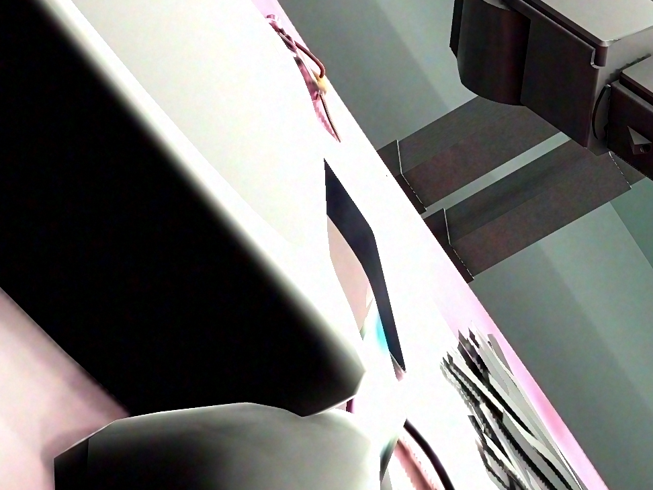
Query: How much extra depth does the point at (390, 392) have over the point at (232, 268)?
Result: 20.4 centimetres
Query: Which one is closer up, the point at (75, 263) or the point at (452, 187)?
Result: the point at (75, 263)
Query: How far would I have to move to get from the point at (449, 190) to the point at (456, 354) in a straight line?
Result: 90.7 centimetres
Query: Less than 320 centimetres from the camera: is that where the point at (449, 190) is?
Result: yes
